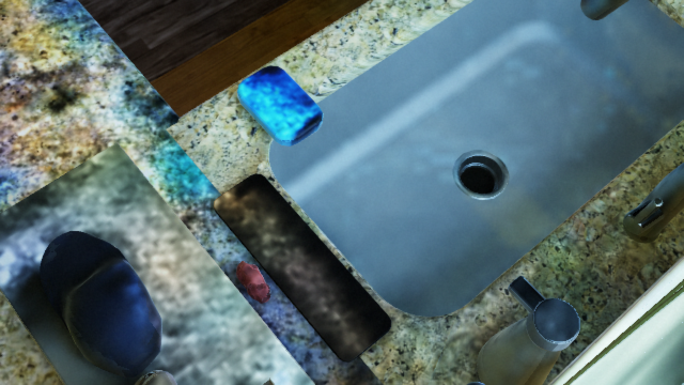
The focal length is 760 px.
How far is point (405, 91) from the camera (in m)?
1.418
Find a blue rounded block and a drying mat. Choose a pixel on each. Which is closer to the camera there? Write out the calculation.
Blue rounded block: at (267, 96), depth ≈ 113.0 cm
Drying mat: at (328, 282), depth ≈ 101.6 cm
Comparison: 101.6 < 113.0
Closer: drying mat
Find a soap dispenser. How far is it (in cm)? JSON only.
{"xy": [515, 351], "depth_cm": 86.7}
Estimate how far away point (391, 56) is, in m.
1.309
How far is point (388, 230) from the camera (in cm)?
134.4
